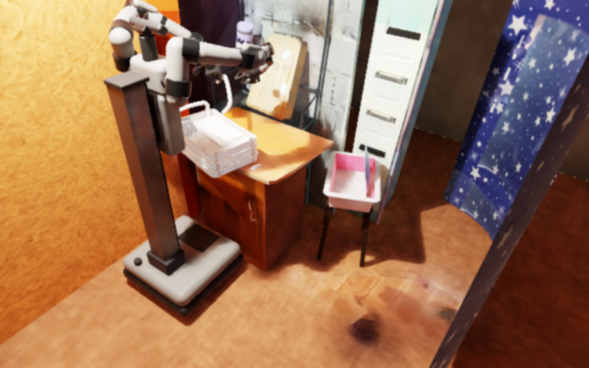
Comparing the blue starry curtain at <567, 120> and the small furniture at <364, 231>, the smaller distance from the camera belongs to the blue starry curtain.
The depth of the white tray at <193, 143> is 1.79 m.
The range from the camera to point <340, 156> is 2.34 m.
The dark shoe rack at <296, 118> lies at roughly 2.35 m from the camera.
The estimated distance from the dark shoe rack at <296, 118> to point <203, 284> is 1.11 m.
Along the camera's viewing axis, point <203, 284> is 2.00 m out.
The camera sees point <456, 296> at a depth of 2.21 m.
The distance between the lens and point <547, 11> is 1.95 m.
